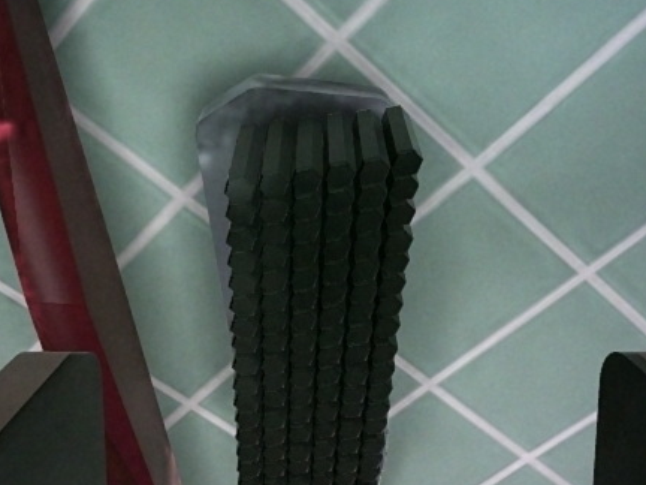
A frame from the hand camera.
Query: From the end effector's own viewpoint, up or down to point at the brush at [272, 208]?
[a] up
[b] down
Result: [a]
Query: Whether the long dark red bar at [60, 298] is to the gripper's right.
[a] Yes
[b] No
Result: [b]
Query: How far must the arm move sideways so the gripper is aligned with the brush (metres)? A rough figure will do.
Result: left: 0.01 meters
